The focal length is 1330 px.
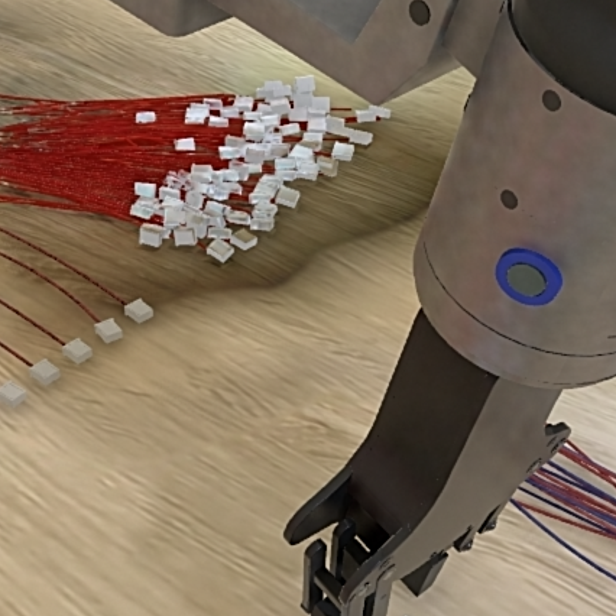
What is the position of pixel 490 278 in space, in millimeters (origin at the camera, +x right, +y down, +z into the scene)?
(38, -6, 276)

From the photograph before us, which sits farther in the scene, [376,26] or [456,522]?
[456,522]

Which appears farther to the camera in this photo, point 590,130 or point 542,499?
point 542,499

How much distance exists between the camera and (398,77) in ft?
0.943

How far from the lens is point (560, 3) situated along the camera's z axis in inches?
9.43

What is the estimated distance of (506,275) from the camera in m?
0.272

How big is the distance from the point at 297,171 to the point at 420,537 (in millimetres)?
304

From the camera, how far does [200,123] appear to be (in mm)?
657

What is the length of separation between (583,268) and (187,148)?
39.8cm

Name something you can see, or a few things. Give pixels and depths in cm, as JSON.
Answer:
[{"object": "red wire", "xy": [7, 392], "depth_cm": 49.9}]

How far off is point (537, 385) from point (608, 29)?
0.088 m

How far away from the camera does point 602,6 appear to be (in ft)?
0.773

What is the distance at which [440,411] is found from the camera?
32.1 centimetres

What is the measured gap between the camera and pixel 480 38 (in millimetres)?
268

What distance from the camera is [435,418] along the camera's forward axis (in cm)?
32.3

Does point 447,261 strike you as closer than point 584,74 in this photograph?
No

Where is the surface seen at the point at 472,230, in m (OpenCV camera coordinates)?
(0.034, -0.016, 0.274)

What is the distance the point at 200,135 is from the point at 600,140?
0.422 meters
